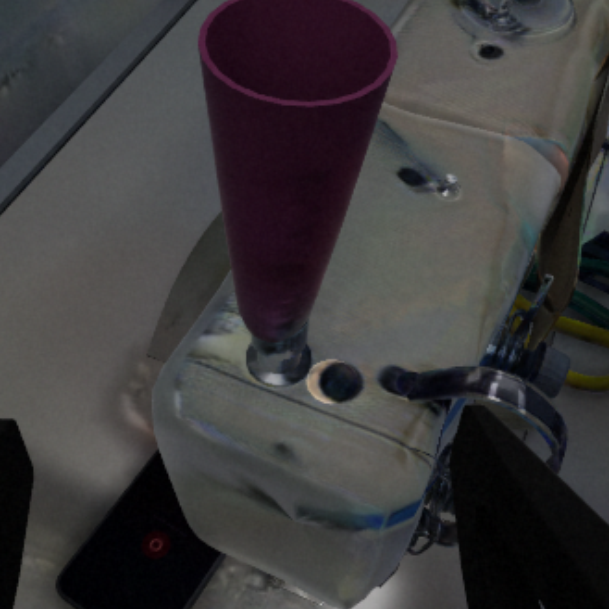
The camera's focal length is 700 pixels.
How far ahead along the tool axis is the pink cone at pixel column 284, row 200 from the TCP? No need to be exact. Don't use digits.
five centimetres
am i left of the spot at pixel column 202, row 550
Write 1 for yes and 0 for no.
0
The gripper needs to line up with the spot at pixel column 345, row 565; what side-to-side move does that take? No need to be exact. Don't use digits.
three centimetres right
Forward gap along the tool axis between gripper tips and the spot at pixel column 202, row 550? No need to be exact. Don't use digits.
fifteen centimetres
